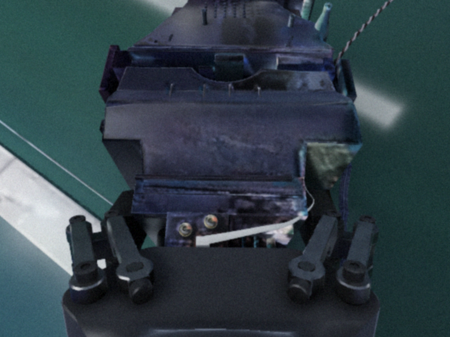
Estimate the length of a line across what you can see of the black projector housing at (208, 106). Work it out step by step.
Actual size: about 12.6 cm
Edge pixels: (104, 111), (355, 99)
Size in the image = sqrt((355 - 104)^2 + (111 - 99)^2) = 251 px
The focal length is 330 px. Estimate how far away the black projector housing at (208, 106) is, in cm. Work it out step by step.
Distance from the camera = focal length * actual size / size in the image = 330 * 12.6 / 251 = 16.6 cm
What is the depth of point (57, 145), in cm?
31.3
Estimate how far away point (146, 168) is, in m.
0.17
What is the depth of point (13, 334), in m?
0.25
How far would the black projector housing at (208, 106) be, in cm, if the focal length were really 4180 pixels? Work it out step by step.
Distance from the camera = focal length * actual size / size in the image = 4180 * 12.6 / 251 = 209.8 cm
